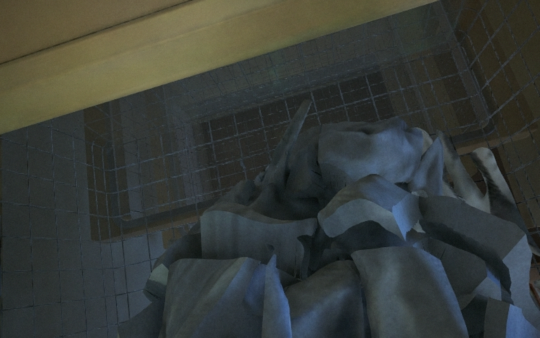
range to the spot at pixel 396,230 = 7 inches.
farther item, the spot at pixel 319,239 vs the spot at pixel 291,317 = The spot at pixel 319,239.
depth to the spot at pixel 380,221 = 7 inches.
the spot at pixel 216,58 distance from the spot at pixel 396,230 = 5 inches.
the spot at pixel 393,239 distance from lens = 8 inches.
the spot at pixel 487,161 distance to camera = 16 inches.
